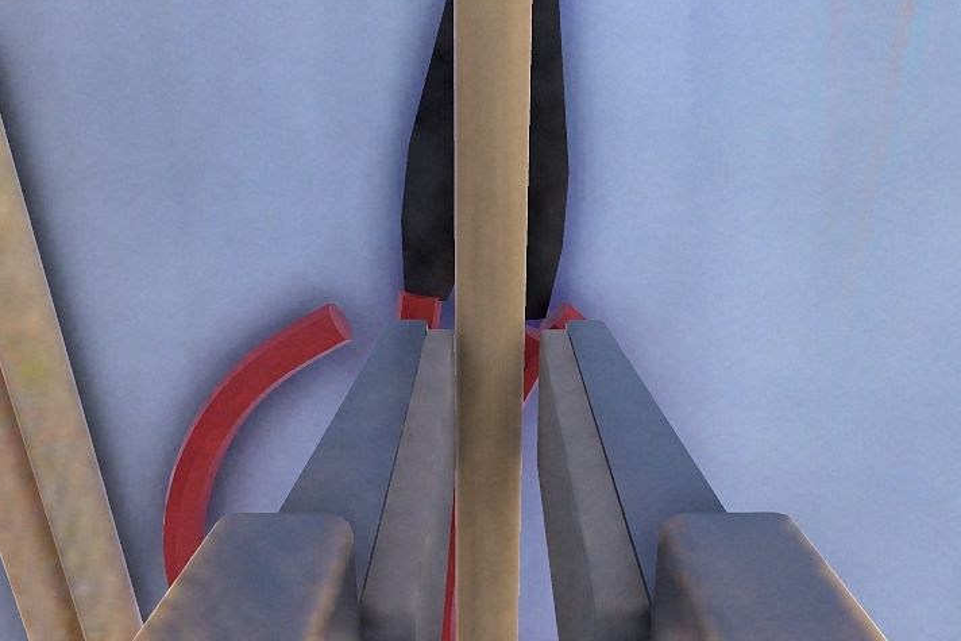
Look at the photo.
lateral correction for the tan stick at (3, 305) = Left
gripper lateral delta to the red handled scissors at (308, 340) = 0.03 meters left
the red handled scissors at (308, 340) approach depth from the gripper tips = 0.03 meters
